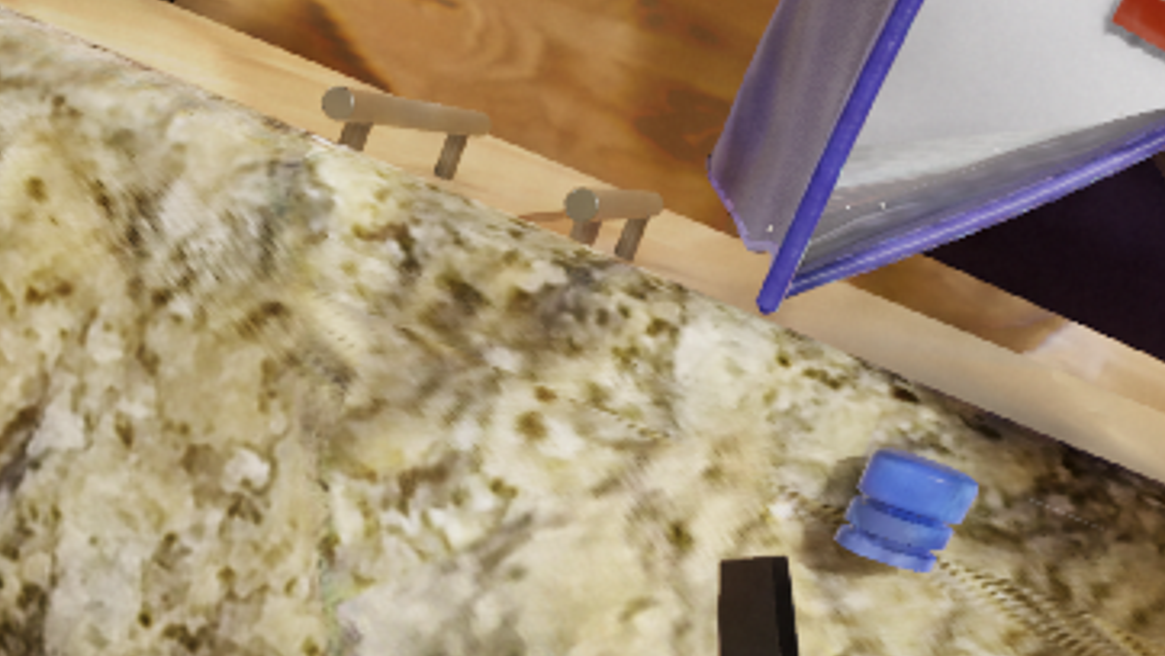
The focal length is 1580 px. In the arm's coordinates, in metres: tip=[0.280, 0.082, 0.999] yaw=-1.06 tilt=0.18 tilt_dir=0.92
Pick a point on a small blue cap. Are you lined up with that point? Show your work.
Small blue cap: at (928, 503)
Spot straight below the gripper: (869, 238)
Gap right in the image ≈ -0.003 m
Gap up in the image ≈ -0.021 m
Image right, in the arm's axes = (cos(yaw), sin(yaw)) = (cos(-1.06), sin(-1.06)) = (0.489, -0.872)
Image up, in the arm's axes = (-sin(yaw), cos(yaw)) = (0.872, 0.489)
Move = gap right × image right + gap up × image up = -0.003 × (0.489, -0.872) + (-0.021) × (0.872, 0.489) = (-0.020, -0.008) m
New position = tip + move = (0.280, 0.082) + (-0.020, -0.008) = (0.260, 0.074) m
Distance to move = √((-0.020)² + (-0.008)²) = 0.022 m
Lined up (within 0.02 m)? 0.022 ≥ 0.02, so no
